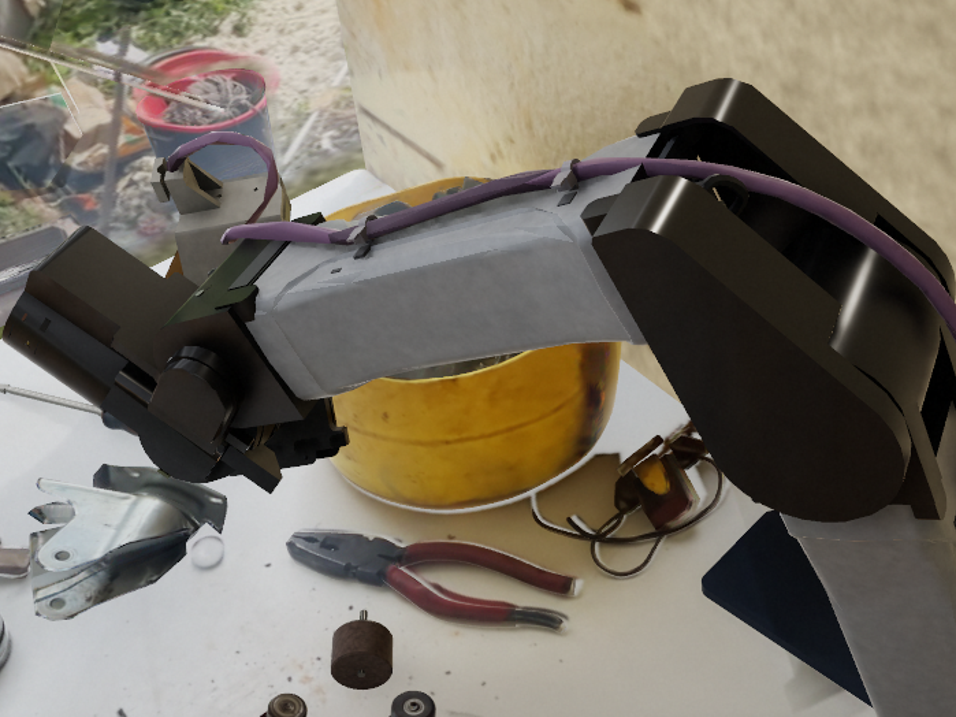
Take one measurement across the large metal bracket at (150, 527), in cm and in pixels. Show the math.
Real size ≈ 12.6 cm
Edge pixels: (30, 553), (226, 512)
Size in pixels = sqrt((226 - 30)^2 + (553 - 512)^2) = 200 px
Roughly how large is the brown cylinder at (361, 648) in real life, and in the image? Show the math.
Real size ≈ 4.8 cm
Edge pixels: (361, 610), (361, 689)
Size in pixels = 689 - 610 = 79 px
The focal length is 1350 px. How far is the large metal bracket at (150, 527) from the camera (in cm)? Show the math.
Depth = focal length * real size / size in pixels = 1350 * 12.6 / 200 = 85.0 cm
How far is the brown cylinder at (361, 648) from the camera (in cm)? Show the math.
Depth = focal length * real size / size in pixels = 1350 * 4.8 / 79 = 82.0 cm
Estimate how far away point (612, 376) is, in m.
0.919
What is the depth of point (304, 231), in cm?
54.1
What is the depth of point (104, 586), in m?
0.847
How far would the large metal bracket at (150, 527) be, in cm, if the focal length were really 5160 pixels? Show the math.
Depth = focal length * real size / size in pixels = 5160 * 12.6 / 200 = 325.1 cm
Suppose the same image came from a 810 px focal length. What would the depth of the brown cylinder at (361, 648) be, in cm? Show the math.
Depth = focal length * real size / size in pixels = 810 * 4.8 / 79 = 49.2 cm
